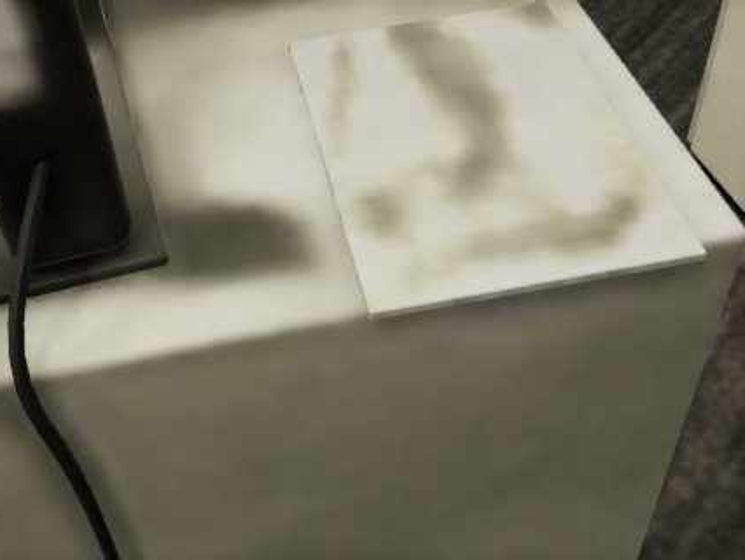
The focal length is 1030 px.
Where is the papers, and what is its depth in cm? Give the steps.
Location: (527, 202)
Edges: (329, 181), (625, 128)
Size in pixels = √((625 − 329)² + (181 − 128)²) = 301 px
Actual size ≈ 9.9 cm
Depth = focal length × actual size / size in pixels = 1030 × 9.9 / 301 = 33.9 cm
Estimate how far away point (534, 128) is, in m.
0.34
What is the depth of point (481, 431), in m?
0.35
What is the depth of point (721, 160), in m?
1.03
